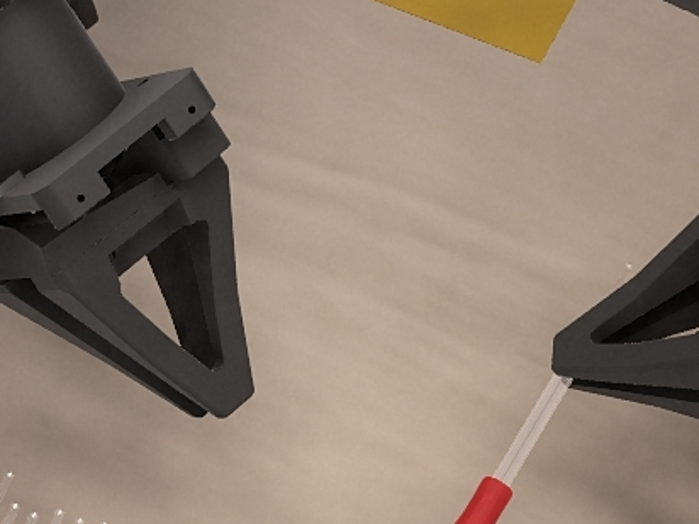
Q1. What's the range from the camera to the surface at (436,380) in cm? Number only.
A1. 106.1

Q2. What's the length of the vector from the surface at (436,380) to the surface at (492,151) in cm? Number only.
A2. 8.9

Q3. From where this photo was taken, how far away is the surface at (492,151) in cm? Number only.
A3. 109.9

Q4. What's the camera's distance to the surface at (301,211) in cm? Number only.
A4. 108.6

